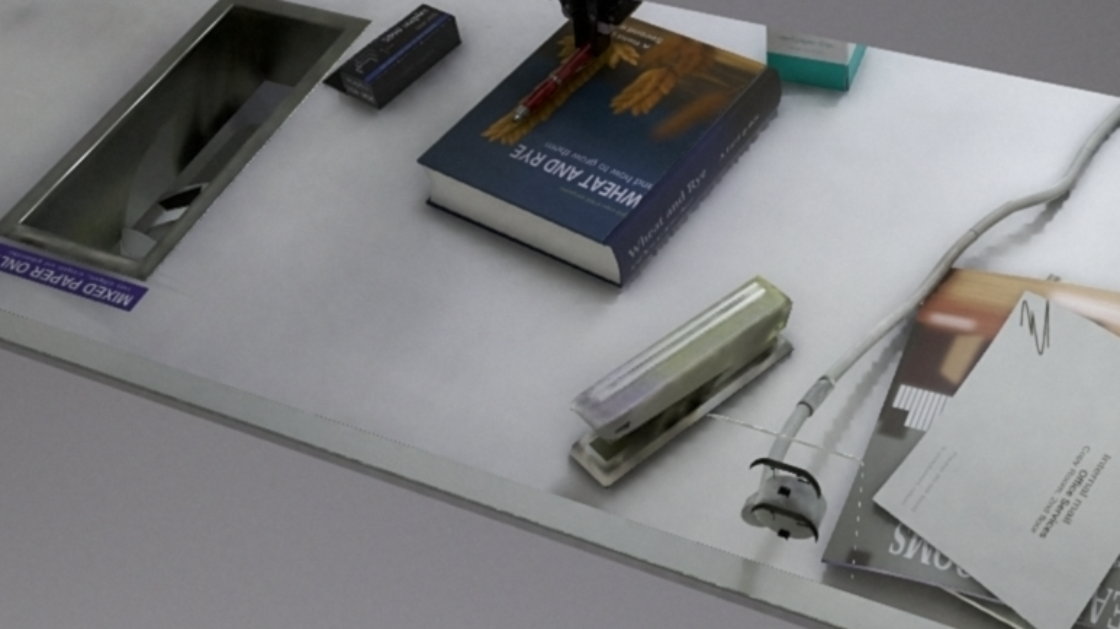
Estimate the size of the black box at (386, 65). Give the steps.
True size ≈ 11.8 cm
Edge pixels: (349, 96), (452, 14)
Apparent size = sqrt((452 - 349)^2 + (96 - 14)^2) = 132 px
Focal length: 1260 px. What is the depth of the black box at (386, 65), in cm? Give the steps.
Distance from the camera = focal length * true size / apparent size = 1260 * 11.8 / 132 = 112.6 cm
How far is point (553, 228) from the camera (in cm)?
95.3
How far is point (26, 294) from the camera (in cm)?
100.4
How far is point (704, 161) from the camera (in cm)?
98.8
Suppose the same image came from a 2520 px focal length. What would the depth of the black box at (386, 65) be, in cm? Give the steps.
Distance from the camera = focal length * true size / apparent size = 2520 * 11.8 / 132 = 225.3 cm
